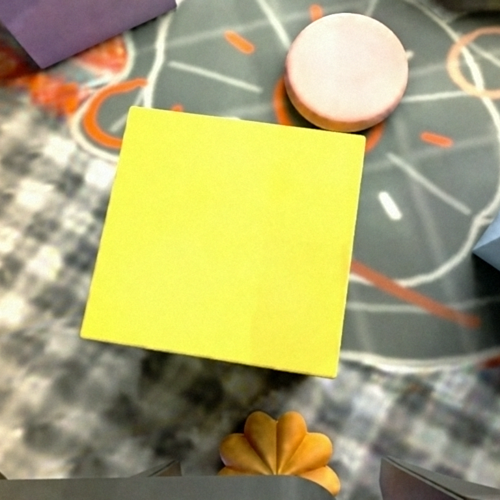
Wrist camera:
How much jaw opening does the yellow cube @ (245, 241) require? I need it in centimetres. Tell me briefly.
About 6.1 cm.
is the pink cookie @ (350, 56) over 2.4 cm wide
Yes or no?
yes
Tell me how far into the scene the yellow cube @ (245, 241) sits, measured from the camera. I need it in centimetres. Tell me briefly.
Around 12.0 cm.
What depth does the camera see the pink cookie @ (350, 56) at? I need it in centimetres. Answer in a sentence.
Its depth is about 18.2 cm.
